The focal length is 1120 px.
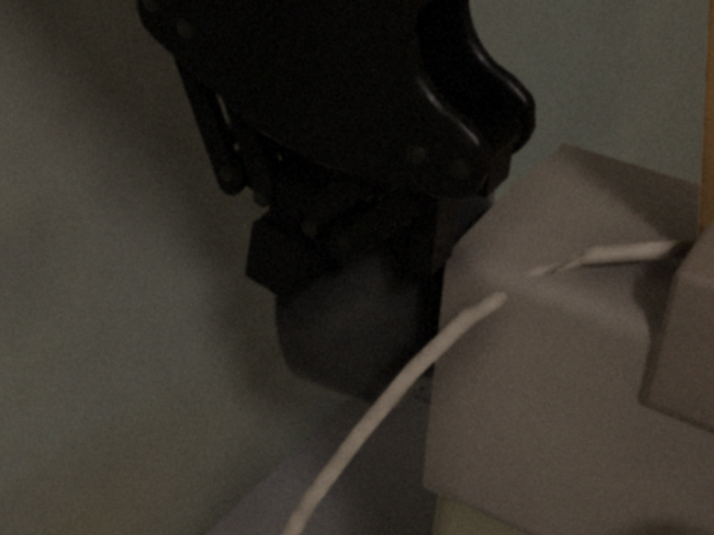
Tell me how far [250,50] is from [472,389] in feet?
0.325

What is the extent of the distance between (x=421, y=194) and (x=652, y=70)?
58.5cm

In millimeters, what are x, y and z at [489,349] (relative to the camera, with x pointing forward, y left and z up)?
(267, -32, -20)

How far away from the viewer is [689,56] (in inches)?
33.28

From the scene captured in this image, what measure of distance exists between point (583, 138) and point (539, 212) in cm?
44.2

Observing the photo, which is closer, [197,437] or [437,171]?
[437,171]

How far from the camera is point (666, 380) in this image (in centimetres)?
23.9

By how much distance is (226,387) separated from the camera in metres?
0.441

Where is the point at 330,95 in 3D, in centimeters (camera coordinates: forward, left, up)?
(23.2, 0.5, 3.6)

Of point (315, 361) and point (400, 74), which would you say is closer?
point (400, 74)

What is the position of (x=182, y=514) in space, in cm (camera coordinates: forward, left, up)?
(44.8, 6.9, -9.8)

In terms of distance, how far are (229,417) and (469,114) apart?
24.6 centimetres

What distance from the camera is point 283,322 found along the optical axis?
0.300 meters

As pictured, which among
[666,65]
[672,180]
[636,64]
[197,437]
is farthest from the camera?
[666,65]

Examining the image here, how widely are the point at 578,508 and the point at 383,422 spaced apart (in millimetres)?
258

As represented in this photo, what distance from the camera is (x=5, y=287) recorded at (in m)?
0.319

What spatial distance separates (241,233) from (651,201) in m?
0.172

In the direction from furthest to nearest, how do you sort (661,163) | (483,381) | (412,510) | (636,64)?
(661,163) → (636,64) → (412,510) → (483,381)

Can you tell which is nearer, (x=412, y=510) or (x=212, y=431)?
(x=212, y=431)

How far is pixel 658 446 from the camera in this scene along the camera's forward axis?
10.00 inches

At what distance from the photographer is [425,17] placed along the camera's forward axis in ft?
0.773

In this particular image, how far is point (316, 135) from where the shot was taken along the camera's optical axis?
240 mm

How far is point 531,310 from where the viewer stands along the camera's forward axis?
0.255 metres
